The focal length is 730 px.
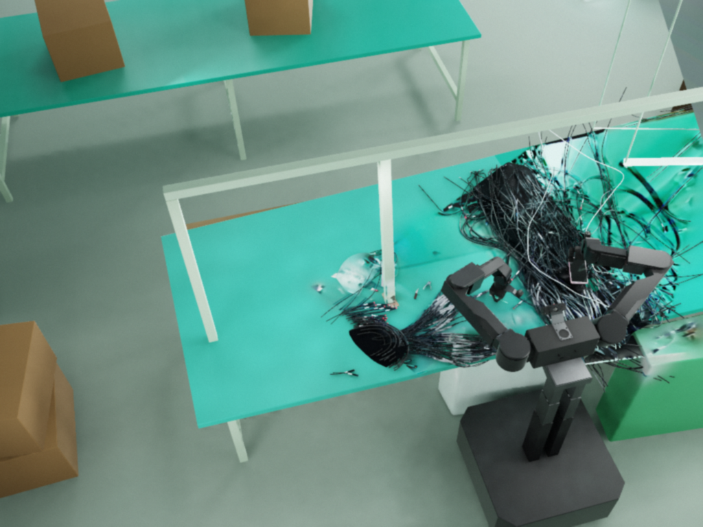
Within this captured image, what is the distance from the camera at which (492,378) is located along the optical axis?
3562mm

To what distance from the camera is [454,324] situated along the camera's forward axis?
3.251m

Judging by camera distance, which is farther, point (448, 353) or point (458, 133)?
point (448, 353)

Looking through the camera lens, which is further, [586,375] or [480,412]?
[480,412]

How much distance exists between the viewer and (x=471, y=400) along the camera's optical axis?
3.700 meters

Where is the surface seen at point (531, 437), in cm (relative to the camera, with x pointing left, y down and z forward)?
(-79.9, 77.1, 324.6)

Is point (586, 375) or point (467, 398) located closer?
point (586, 375)

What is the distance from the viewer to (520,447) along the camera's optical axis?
11.162 ft

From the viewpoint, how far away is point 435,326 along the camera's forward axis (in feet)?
10.638

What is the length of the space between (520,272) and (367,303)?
2.406ft

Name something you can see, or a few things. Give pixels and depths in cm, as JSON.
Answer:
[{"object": "pale rectangular post", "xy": [386, 226], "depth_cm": 295.2}, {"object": "clear plastic bag", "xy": [353, 274], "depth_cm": 346.1}]

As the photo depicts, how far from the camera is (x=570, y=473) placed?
130.46 inches

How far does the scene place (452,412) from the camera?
12.421 ft

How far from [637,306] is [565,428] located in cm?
63.5

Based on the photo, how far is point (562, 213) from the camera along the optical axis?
366.4 cm

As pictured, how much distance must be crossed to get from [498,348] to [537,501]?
2.779 ft

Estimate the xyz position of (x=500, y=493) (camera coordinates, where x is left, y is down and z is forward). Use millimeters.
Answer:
(-662, 1023, 3264)

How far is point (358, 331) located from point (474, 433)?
30.56 inches
